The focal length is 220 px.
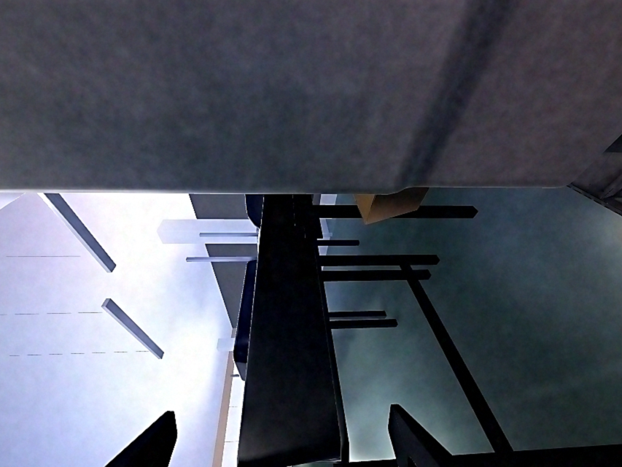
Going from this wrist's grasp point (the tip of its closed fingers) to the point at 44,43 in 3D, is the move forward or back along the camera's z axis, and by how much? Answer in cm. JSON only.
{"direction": "back", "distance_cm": 1.9}

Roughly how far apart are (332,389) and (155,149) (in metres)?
0.14

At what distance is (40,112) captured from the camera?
0.275ft

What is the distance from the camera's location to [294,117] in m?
0.10

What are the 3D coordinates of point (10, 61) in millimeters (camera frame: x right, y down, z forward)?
(-116, -66, 72)

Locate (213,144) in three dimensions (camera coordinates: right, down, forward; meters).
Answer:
(-0.050, -0.044, 0.105)

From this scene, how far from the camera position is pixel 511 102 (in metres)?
0.12

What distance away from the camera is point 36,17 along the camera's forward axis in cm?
6.7

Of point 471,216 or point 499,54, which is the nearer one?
point 499,54

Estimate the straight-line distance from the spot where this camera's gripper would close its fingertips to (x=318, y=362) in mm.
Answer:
27

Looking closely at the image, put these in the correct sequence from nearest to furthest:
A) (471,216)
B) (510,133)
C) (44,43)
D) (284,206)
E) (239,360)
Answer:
(44,43) < (510,133) < (284,206) < (239,360) < (471,216)

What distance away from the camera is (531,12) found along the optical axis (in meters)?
0.10

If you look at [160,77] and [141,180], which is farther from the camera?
[141,180]

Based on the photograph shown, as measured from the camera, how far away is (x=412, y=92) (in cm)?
10.3

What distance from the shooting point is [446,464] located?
6.6 cm

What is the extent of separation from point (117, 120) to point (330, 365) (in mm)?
152

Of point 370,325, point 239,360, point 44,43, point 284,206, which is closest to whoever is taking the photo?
point 44,43

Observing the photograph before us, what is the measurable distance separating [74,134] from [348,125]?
5.10 inches

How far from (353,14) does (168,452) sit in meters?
0.18

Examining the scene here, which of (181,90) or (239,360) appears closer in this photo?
(181,90)

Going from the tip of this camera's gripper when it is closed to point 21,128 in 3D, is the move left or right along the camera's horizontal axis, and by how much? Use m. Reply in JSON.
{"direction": "left", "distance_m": 0.120}

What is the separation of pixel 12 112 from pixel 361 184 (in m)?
0.17

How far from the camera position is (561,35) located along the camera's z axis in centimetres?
10.7

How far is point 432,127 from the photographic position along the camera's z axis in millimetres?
119

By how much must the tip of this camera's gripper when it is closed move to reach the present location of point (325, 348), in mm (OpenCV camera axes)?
(19, -18, 23)

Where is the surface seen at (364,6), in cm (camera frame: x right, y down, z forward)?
(1.8, -8.1, 8.1)

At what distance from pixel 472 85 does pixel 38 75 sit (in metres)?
0.19
